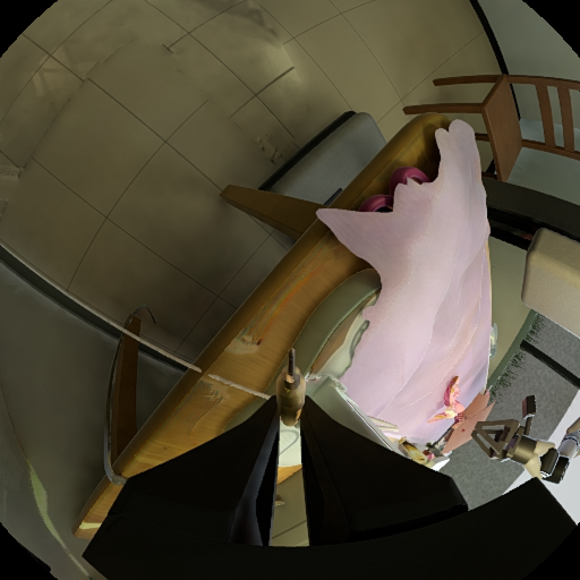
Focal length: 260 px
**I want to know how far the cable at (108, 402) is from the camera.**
About 20.3 cm.

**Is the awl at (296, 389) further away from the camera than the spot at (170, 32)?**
Nope

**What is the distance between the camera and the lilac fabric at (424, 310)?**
Approximately 16.7 cm.

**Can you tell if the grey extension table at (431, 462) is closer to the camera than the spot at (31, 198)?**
Yep

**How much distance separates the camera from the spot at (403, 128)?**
Close to 14.3 cm.

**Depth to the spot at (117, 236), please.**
Depth: 68.8 cm.

